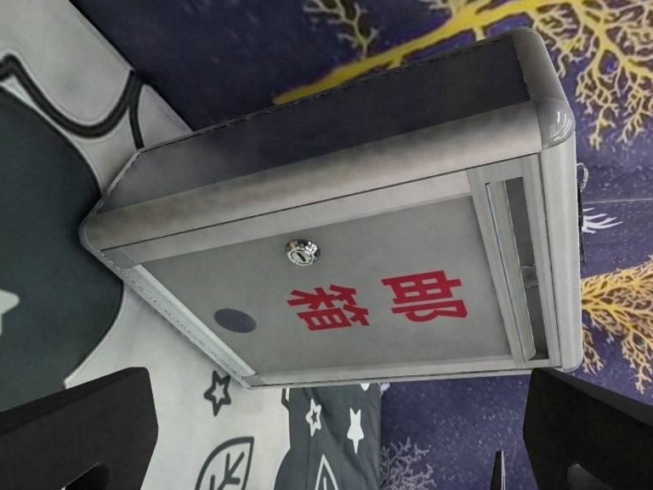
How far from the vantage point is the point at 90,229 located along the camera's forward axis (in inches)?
10.69

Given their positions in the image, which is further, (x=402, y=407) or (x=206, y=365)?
(x=402, y=407)

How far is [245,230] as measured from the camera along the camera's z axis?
24.2cm

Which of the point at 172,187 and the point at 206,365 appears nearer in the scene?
the point at 172,187

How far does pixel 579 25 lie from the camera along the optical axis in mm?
304

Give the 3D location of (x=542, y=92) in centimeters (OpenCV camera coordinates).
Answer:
(9.0, -6.4, 17.8)

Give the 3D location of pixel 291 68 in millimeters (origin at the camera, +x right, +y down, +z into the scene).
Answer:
(-25, -129, 321)

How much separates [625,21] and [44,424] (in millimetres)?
393

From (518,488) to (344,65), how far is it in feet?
1.998

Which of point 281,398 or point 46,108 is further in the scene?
point 281,398

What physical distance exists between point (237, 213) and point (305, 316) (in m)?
0.099

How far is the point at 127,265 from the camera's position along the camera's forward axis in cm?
28.6

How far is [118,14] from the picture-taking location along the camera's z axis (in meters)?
0.314

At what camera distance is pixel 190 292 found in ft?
0.986

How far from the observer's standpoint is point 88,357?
0.280m

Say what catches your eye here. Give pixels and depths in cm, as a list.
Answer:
- silver metal mailbox (479, 193): 19.8 cm

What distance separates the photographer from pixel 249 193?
0.226 m

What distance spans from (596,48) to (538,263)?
20.2cm
